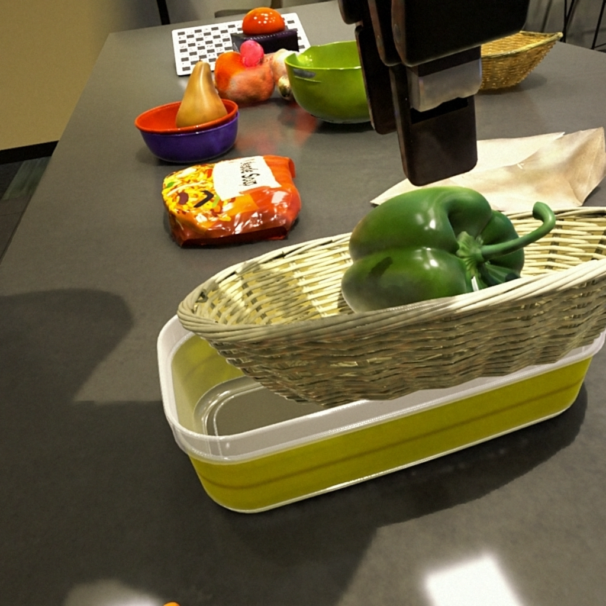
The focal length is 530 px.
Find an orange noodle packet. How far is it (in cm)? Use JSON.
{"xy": [258, 181], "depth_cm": 53.6}
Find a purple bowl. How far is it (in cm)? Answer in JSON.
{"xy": [179, 144], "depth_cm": 68.1}
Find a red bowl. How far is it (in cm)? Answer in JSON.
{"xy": [157, 121], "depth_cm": 76.5}
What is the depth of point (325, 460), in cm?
25.8
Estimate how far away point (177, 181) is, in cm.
55.9
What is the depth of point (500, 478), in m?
0.277
